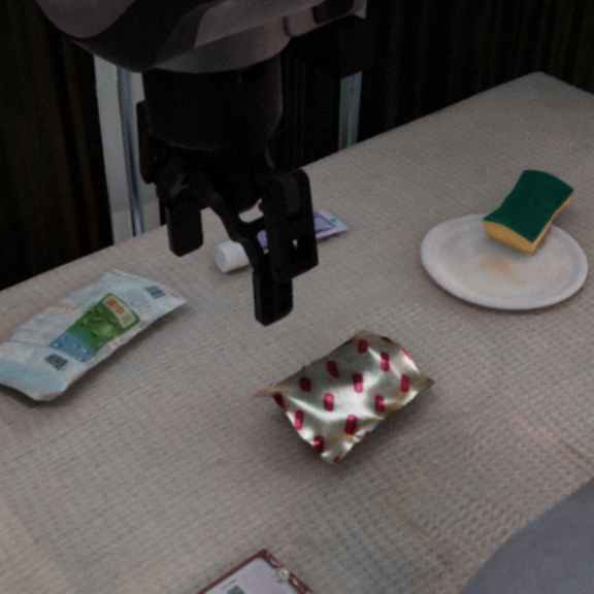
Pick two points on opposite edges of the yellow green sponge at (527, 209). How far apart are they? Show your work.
Physical size ≈ 5.9 cm
Edge pixels: (508, 195), (549, 225)
Size in pixels = √((549 − 508)² + (225 − 195)²) = 51 px
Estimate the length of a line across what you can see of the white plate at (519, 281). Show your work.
Physical size ≈ 17.6 cm
Edge pixels: (419, 248), (585, 276)
Size in pixels = √((585 − 419)² + (276 − 248)²) = 168 px
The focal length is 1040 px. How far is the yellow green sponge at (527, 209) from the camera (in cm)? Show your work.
Depth = focal length × physical size ÷ size in pixels = 1040 × 5.9 ÷ 51 = 120.3 cm
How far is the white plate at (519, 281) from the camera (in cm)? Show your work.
Depth = focal length × physical size ÷ size in pixels = 1040 × 17.6 ÷ 168 = 109.0 cm
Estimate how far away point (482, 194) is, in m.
1.252
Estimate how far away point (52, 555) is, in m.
0.834
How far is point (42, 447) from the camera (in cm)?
92.9
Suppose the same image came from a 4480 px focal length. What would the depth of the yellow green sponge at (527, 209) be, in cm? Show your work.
Depth = focal length × physical size ÷ size in pixels = 4480 × 5.9 ÷ 51 = 518.3 cm
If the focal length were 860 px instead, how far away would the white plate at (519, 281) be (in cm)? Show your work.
Depth = focal length × physical size ÷ size in pixels = 860 × 17.6 ÷ 168 = 90.1 cm
